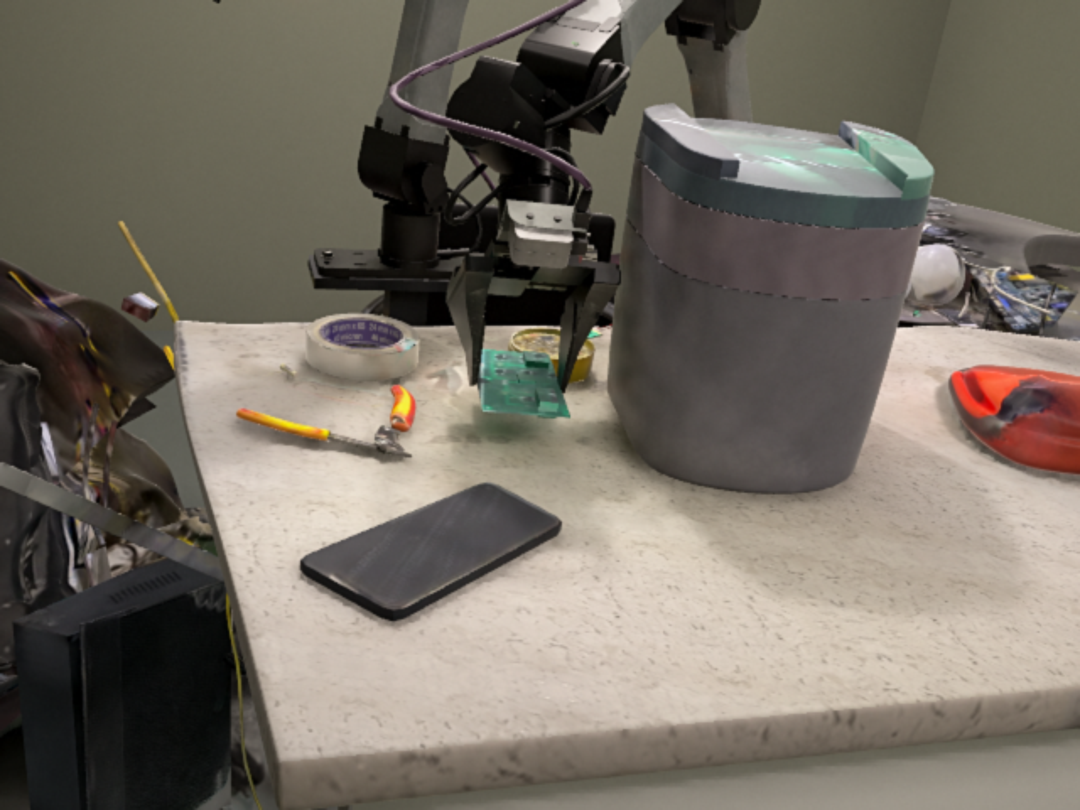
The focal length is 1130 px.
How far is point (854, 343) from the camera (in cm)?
83.3
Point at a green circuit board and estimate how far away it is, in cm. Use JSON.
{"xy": [515, 375], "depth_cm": 93.7}
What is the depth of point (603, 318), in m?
1.998
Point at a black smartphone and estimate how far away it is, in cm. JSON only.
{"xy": [441, 556], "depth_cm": 72.9}
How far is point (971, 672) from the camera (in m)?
0.695
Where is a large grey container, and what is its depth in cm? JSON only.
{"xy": [751, 400], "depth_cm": 83.8}
